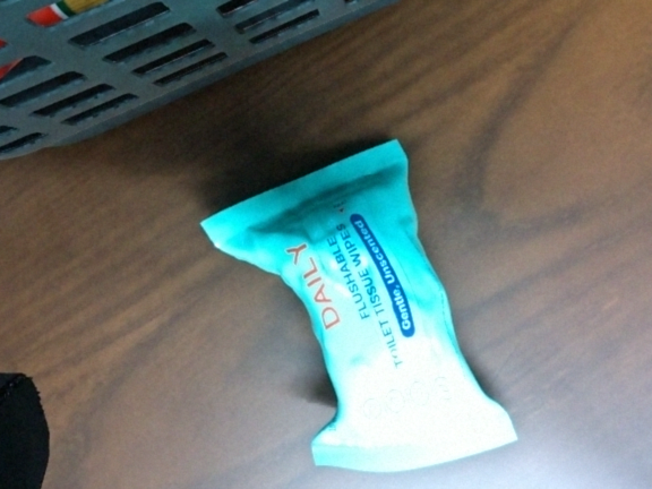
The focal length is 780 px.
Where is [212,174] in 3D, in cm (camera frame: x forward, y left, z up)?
(33.3, 4.8, 3.0)

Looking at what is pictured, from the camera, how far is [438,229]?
1.045 feet

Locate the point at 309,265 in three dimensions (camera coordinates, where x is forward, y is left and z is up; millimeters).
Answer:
(279, 6, -8)

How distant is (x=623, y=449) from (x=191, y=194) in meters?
0.206

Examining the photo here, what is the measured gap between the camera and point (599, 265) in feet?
1.013

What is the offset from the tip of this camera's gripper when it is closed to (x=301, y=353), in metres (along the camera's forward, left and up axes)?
(0.229, 0.015, -0.024)

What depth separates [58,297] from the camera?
0.340m

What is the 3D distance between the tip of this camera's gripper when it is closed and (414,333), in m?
0.182

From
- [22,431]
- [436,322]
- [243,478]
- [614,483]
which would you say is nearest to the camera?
[22,431]

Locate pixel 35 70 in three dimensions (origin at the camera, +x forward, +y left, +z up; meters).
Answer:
(0.220, 0.081, 0.048)

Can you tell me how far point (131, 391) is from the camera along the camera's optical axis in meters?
0.333

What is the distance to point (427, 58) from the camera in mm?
323

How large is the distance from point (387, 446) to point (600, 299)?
105 millimetres

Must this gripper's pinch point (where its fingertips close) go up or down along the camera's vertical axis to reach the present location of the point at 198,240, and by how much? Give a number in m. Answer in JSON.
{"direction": "up", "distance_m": 0.023}

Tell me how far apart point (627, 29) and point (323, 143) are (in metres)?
0.133

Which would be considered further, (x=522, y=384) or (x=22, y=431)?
(x=522, y=384)

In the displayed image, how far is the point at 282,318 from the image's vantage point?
32.6 centimetres

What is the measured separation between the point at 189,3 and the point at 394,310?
0.126 metres

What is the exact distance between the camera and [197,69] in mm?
284

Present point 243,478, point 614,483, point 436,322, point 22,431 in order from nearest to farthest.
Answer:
1. point 22,431
2. point 436,322
3. point 614,483
4. point 243,478

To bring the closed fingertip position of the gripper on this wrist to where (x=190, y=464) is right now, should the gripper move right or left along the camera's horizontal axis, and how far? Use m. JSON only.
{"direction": "left", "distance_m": 0.062}

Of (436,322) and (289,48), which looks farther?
(289,48)

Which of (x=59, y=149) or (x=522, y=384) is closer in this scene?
(x=522, y=384)

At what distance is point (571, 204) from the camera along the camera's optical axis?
0.312 m

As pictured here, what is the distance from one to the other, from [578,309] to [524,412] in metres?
0.047

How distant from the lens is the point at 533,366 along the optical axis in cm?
31.0

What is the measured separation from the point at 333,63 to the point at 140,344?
0.474ft
